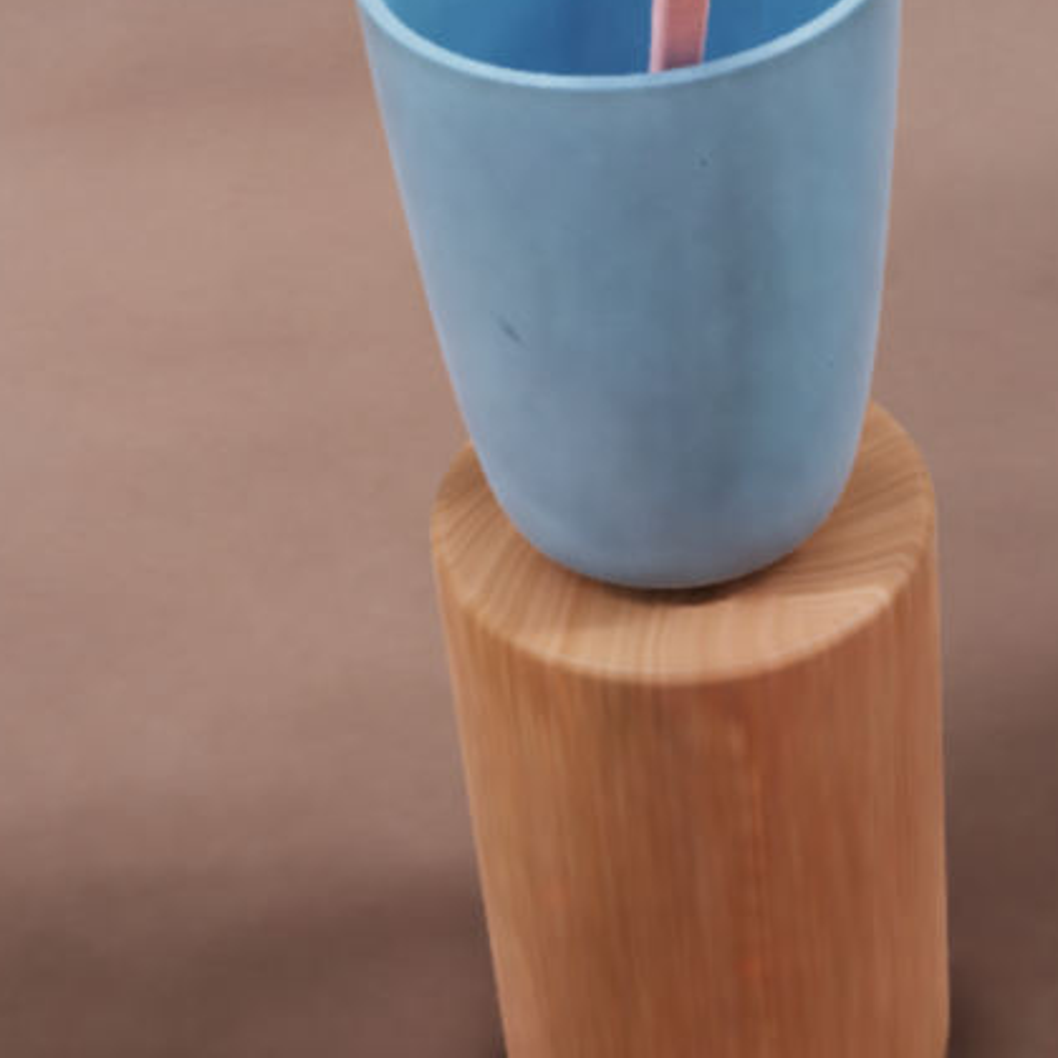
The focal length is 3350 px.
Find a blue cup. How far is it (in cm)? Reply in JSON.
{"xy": [725, 263], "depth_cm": 47.0}
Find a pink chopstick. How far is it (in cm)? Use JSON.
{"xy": [677, 18], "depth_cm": 44.0}
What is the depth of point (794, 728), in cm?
51.6
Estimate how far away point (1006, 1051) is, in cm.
60.0
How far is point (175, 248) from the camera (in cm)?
83.4
